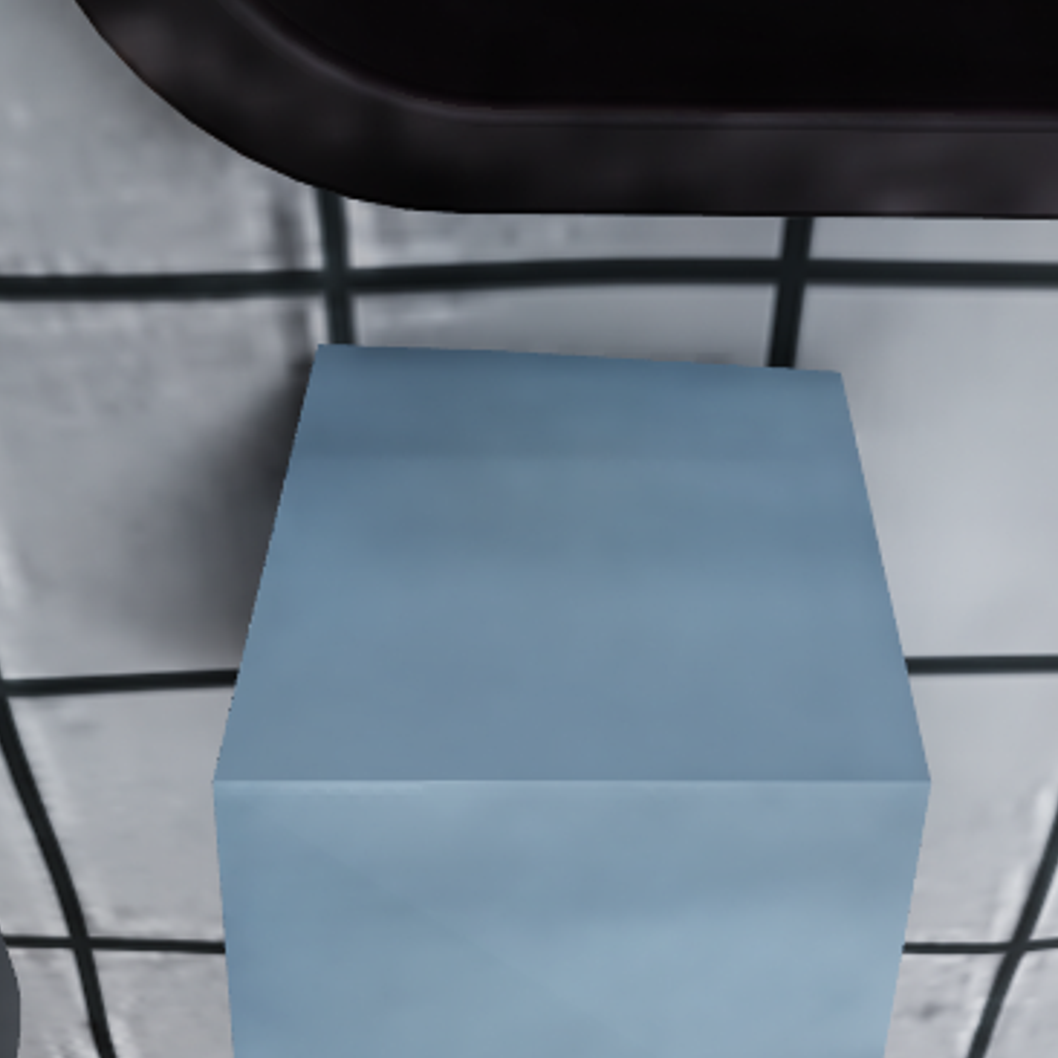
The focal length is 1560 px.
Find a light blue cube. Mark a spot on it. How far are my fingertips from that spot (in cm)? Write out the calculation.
Where the fingertips would meet: pixel (569, 870), depth ≈ 12.1 cm
Light blue cube: pixel (648, 799), depth ≈ 10.0 cm
Forward = object depth − fingertip depth = 10.0 − 12.1 = -2.1 cm
Right of the fingertips ≈ 0.4 cm
Down from the fingertips ≈ -0.9 cm
Distance = √(forward² + right² + down²) = √((-2.1)² + 0.4² + (-0.9)²) = 2.3 cm
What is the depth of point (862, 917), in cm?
10.8
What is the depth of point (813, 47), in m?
0.084
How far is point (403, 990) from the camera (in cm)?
11.1
